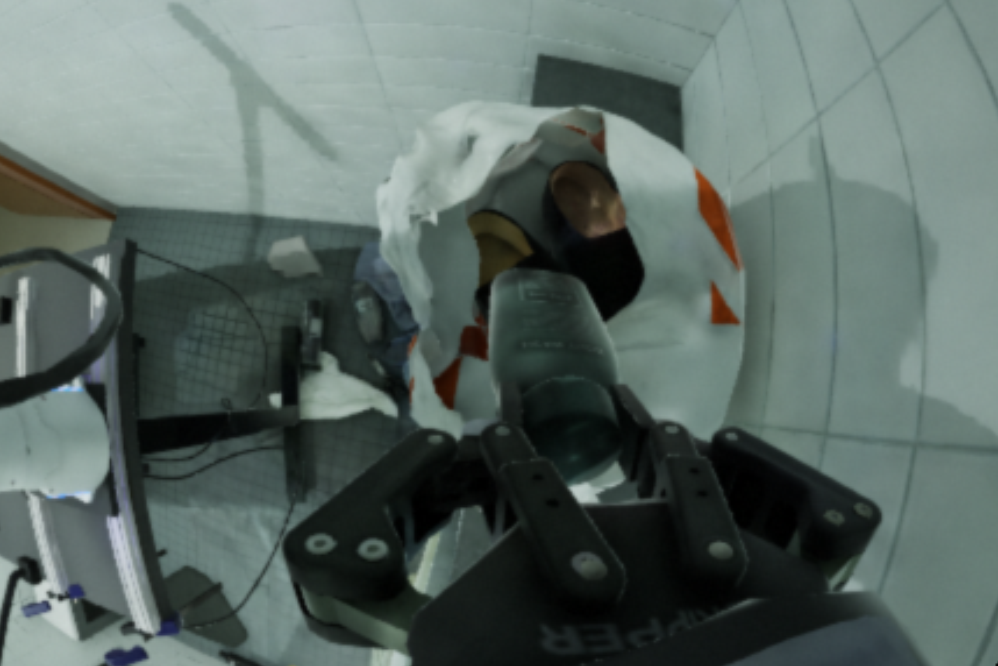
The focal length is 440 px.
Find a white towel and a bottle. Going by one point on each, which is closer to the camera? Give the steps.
White towel: at (336, 394), depth: about 136.5 cm
Bottle: at (557, 313), depth: about 19.9 cm
Compare the depths: 19.9 < 136.5
Answer: bottle
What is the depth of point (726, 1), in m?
0.34
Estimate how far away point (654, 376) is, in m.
0.27
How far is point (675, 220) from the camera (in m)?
0.30
